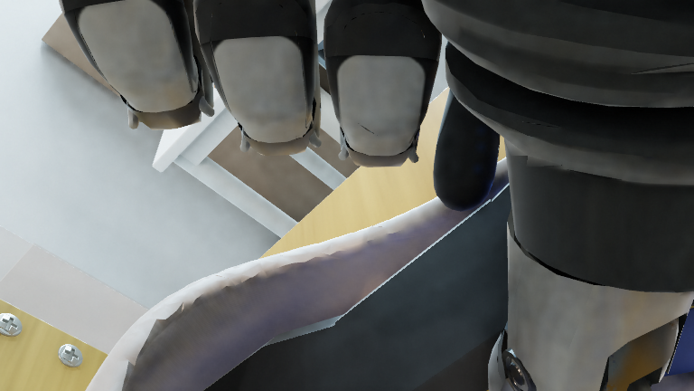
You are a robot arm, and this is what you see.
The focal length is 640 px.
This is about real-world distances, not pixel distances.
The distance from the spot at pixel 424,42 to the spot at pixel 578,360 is 1.4 in.
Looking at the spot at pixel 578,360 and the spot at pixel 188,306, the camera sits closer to the spot at pixel 578,360.
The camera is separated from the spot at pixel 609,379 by 2.6 in.
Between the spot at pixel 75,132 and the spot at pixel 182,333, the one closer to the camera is the spot at pixel 182,333.
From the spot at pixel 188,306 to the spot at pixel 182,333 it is 0.7 in.
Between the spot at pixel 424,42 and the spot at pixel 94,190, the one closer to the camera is the spot at pixel 424,42.
